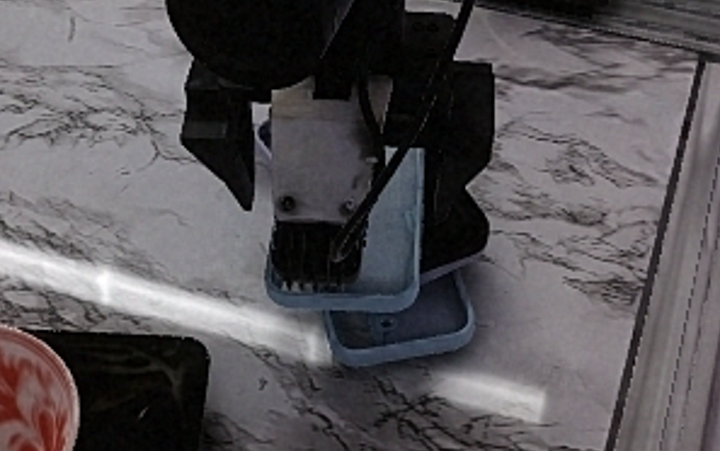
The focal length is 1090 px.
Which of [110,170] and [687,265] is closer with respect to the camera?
[687,265]

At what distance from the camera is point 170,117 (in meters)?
0.69

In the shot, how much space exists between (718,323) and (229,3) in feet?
1.14

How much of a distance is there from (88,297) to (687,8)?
0.47 metres

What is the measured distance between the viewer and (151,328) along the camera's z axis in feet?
1.88

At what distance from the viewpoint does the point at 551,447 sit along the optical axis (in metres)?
0.52

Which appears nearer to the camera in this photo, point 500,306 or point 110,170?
point 500,306

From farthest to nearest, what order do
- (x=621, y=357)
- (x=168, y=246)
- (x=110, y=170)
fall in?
1. (x=110, y=170)
2. (x=168, y=246)
3. (x=621, y=357)

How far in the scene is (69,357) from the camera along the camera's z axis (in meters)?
0.54

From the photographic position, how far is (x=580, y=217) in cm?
62.7

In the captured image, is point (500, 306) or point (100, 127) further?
point (100, 127)

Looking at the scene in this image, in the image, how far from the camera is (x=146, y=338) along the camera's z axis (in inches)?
21.14

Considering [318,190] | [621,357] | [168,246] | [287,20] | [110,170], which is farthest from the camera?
[110,170]

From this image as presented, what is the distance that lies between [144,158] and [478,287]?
0.725ft

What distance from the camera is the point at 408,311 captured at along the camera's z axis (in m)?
0.57

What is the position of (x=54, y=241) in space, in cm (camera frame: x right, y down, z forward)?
(-17.1, 0.9, 61.7)

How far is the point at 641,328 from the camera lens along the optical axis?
595 mm

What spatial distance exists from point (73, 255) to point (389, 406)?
201 mm

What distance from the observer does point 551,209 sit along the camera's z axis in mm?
632

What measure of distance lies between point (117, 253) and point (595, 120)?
1.001 feet

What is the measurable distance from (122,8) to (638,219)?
0.39 meters

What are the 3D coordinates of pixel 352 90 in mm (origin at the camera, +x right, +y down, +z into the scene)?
(-3, -57, 460)

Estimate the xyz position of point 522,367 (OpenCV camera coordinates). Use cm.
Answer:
(8.3, 7.3, 55.4)
